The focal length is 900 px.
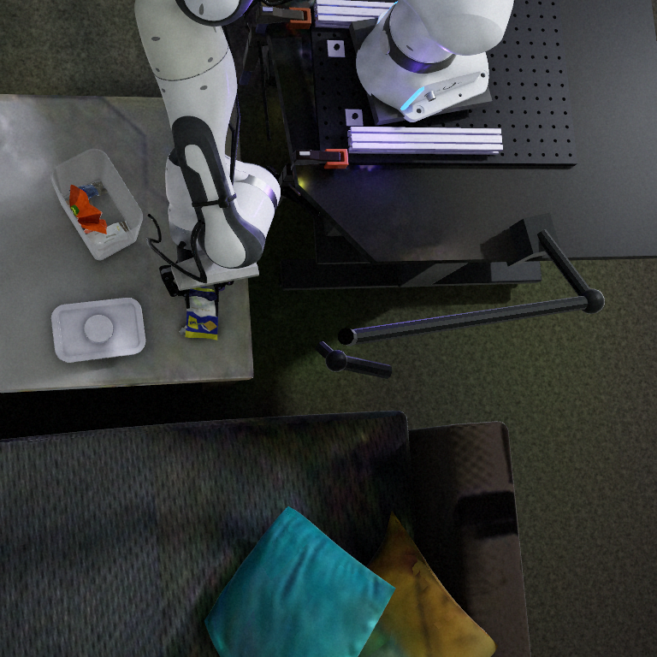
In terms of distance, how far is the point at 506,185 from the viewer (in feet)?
5.020

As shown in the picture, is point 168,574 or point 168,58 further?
point 168,574

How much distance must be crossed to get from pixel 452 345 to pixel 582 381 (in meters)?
0.367

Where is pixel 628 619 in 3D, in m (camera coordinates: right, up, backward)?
(0.762, -0.740, -2.274)

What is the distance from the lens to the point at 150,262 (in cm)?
168.4

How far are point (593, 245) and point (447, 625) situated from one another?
700 mm

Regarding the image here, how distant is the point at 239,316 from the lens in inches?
67.23

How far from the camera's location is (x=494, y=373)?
2289mm

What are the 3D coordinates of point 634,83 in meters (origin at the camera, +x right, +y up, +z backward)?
(0.553, 0.443, -1.619)

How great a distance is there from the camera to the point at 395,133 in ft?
4.798

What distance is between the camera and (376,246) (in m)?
1.459

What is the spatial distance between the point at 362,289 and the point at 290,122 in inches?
32.74

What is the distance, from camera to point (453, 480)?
1604 mm

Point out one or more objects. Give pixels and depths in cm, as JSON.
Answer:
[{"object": "blue yellow wrapper", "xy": [201, 308], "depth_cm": 163.8}, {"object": "white container", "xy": [80, 334], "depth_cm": 160.3}, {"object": "teal cushion", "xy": [333, 617], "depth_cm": 144.8}, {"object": "clear storage container", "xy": [75, 167], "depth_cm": 156.5}, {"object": "orange wrapper", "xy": [92, 216], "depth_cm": 156.2}]

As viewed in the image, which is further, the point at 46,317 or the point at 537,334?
the point at 537,334

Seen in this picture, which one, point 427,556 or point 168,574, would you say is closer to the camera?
point 168,574

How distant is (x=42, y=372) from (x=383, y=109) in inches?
29.96

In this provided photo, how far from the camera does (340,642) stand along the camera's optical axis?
1.433 metres
